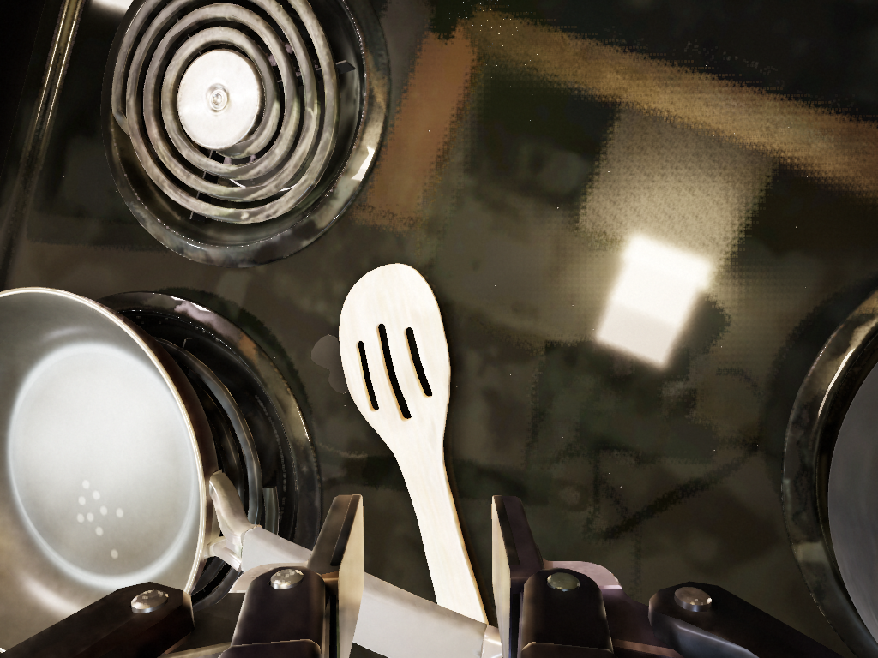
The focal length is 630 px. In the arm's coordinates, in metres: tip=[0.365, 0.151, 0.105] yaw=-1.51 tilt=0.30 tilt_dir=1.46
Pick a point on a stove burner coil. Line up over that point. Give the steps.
Stove burner coil: at (222, 80)
Spot straight below the gripper: (540, 402)
Offset right in the image ≈ -0.172 m
Offset up in the image ≈ 0.170 m
Image right, in the arm's axes = (cos(yaw), sin(yaw)) = (cos(-1.51), sin(-1.51)) = (0.061, -0.998)
Image up, in the arm's axes = (-sin(yaw), cos(yaw)) = (0.998, 0.061)
Move = offset right × image right + offset up × image up = -0.172 × (0.061, -0.998) + 0.170 × (0.998, 0.061) = (0.159, 0.182) m
New position = tip + move = (0.365, 0.151) + (0.159, 0.182) = (0.524, 0.333) m
Length of the move = √(0.159² + 0.182²) = 0.242 m
Already lined up (within 0.02 m)? 0.242 ≥ 0.02, so no
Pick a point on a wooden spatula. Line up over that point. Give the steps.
Wooden spatula: at (408, 302)
Spot straight below the gripper: (540, 402)
Offset right in the image ≈ -0.066 m
Offset up in the image ≈ 0.049 m
Image right, in the arm's axes = (cos(yaw), sin(yaw)) = (cos(-1.51), sin(-1.51)) = (0.061, -0.998)
Image up, in the arm's axes = (-sin(yaw), cos(yaw)) = (0.998, 0.061)
Move = offset right × image right + offset up × image up = -0.066 × (0.061, -0.998) + 0.049 × (0.998, 0.061) = (0.045, 0.069) m
New position = tip + move = (0.365, 0.151) + (0.045, 0.069) = (0.410, 0.220) m
Length of the move = √(0.045² + 0.069²) = 0.082 m
Already lined up (within 0.02 m)? 0.082 ≥ 0.02, so no
